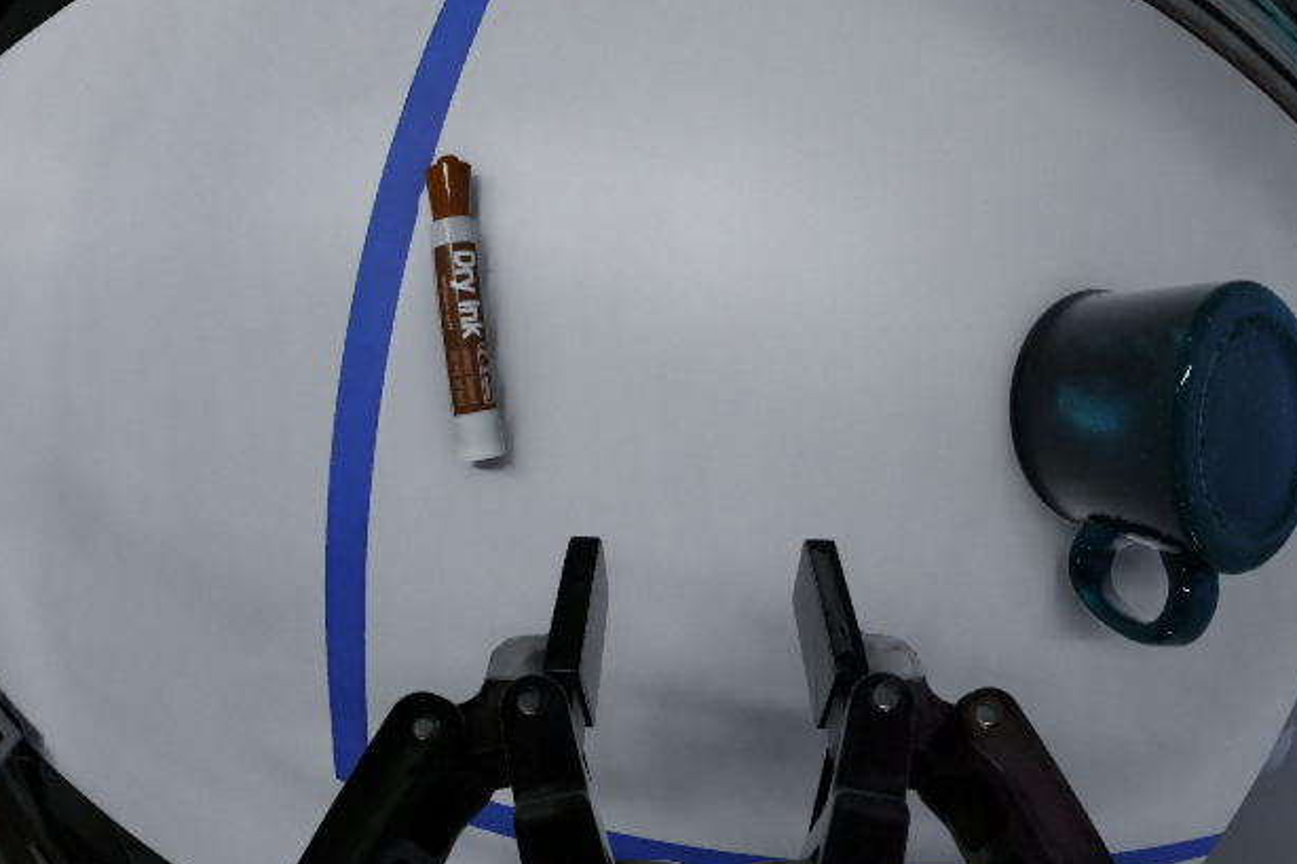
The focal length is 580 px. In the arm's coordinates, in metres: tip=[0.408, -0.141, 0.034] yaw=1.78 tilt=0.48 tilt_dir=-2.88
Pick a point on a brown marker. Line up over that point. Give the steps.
Brown marker: pixel (472, 396)
Spot straight below the gripper: (701, 495)
Offset right in the picture ≈ -0.083 m
Offset up in the picture ≈ 0.039 m
Picture right, in the arm's axes = (cos(yaw), sin(yaw)) = (cos(1.78), sin(1.78)) = (-0.208, 0.978)
Picture up, in the arm's axes = (-sin(yaw), cos(yaw)) = (-0.978, -0.208)
Move = offset right · picture right + offset up · picture up = -0.083 · (-0.208, 0.978) + 0.039 · (-0.978, -0.208) = (-0.021, -0.089) m
Target = tip + move = (0.408, -0.141) + (-0.021, -0.089) = (0.387, -0.230) m
Length of the move = √((-0.021)² + (-0.089)²) = 0.091 m
Lined up already (within 0.02 m)? 0.091 ≥ 0.02, so no
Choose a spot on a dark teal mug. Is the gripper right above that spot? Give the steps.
Dark teal mug: pixel (1154, 377)
Spot straight below the gripper: (701, 495)
Offset right in the picture ≈ 0.129 m
Offset up in the picture ≈ 0.051 m
Picture right, in the arm's axes = (cos(yaw), sin(yaw)) = (cos(1.78), sin(1.78)) = (-0.208, 0.978)
Picture up, in the arm's axes = (-sin(yaw), cos(yaw)) = (-0.978, -0.208)
Move = offset right · picture right + offset up · picture up = 0.129 · (-0.208, 0.978) + 0.051 · (-0.978, -0.208) = (-0.077, 0.116) m
Target = tip + move = (0.408, -0.141) + (-0.077, 0.116) = (0.331, -0.025) m
Length of the move = √((-0.077)² + 0.116²) = 0.139 m
Lined up (within 0.02 m)? 0.139 ≥ 0.02, so no
